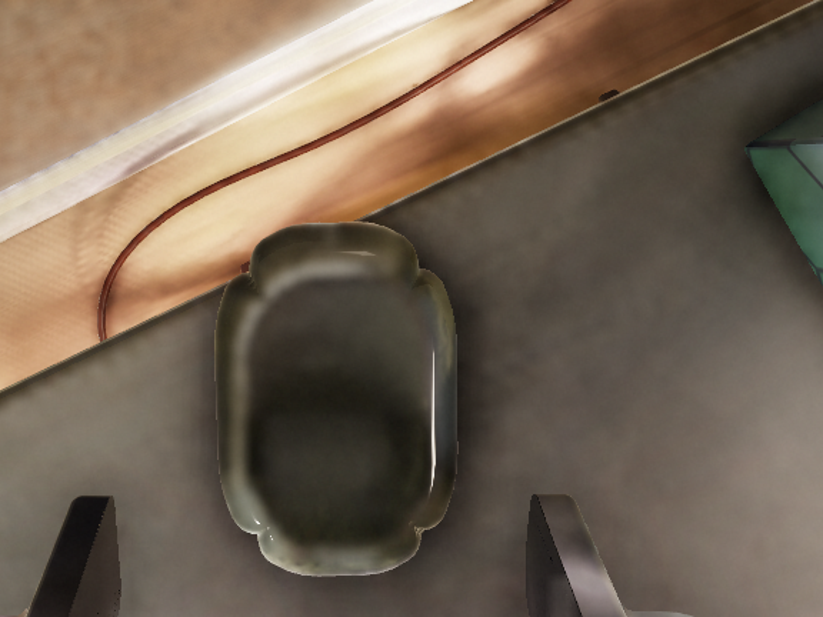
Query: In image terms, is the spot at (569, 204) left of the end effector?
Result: no
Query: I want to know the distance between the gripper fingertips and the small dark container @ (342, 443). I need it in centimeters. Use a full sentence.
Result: The gap between the jaw tips and the small dark container @ (342, 443) is about 1.7 centimeters.
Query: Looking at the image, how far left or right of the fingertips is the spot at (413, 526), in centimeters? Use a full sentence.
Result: Centering the tool tip on the spot at (413, 526) calls for a sideways translation of 1.7 centimeters right.
